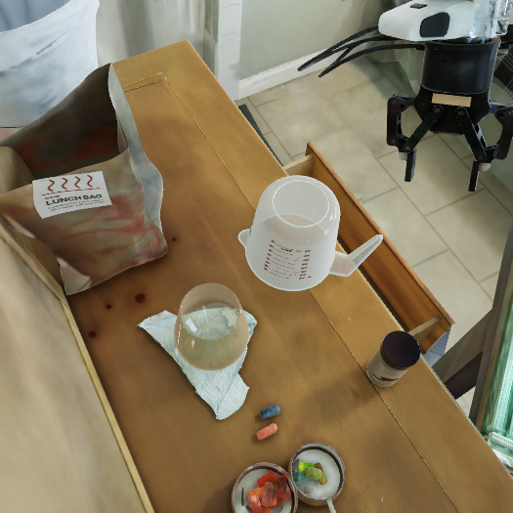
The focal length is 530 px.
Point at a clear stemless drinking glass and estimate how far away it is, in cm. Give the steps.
Position in the image: (210, 315)
Edges: (211, 283), (211, 370)
Size in pixels = 370 - 283 = 87 px
Physical size ≈ 10.4 cm
Distance = focal length * physical size / size in pixels = 530 * 10.4 / 87 = 63.4 cm
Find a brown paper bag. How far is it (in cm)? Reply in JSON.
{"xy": [105, 173], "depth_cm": 53.0}
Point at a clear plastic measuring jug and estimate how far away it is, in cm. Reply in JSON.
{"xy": [280, 235], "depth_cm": 66.0}
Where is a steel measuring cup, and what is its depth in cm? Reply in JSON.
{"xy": [331, 469], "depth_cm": 62.3}
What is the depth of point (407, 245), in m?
1.815
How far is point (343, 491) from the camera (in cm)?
61.5
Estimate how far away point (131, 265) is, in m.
0.720
